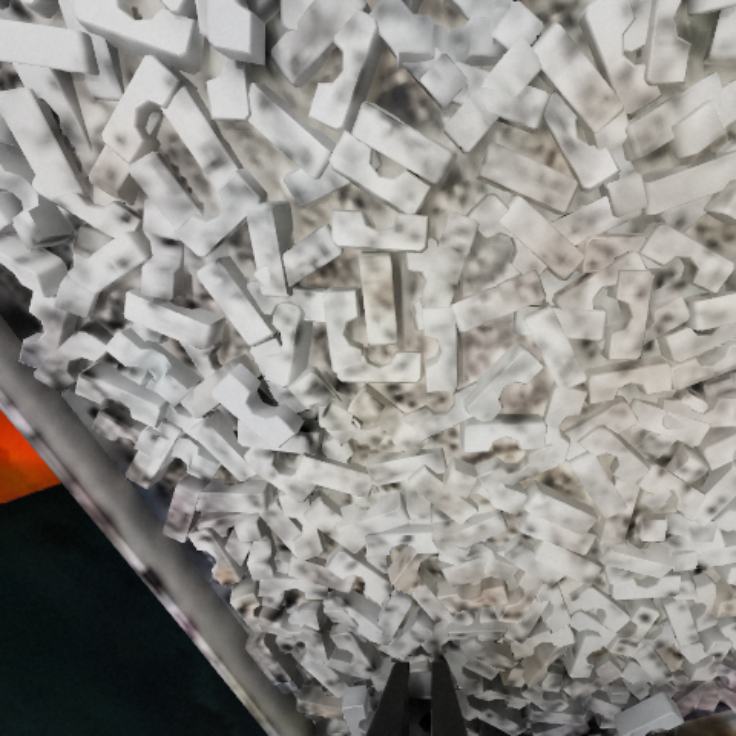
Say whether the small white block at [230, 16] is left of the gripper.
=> yes
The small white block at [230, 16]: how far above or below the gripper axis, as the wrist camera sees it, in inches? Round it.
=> 5 inches up
